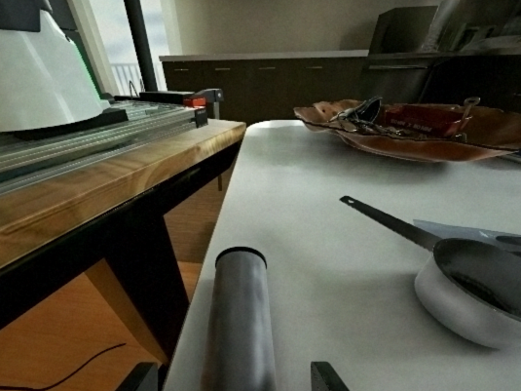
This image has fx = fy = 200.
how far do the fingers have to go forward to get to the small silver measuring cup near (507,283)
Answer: 3.7 centimetres
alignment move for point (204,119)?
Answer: Left 7.4 centimetres / up 30.6 centimetres
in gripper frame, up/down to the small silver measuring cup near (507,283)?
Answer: Up 2.8 centimetres
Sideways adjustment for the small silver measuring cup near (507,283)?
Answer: Right 16.3 centimetres
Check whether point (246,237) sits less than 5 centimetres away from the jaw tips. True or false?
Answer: False
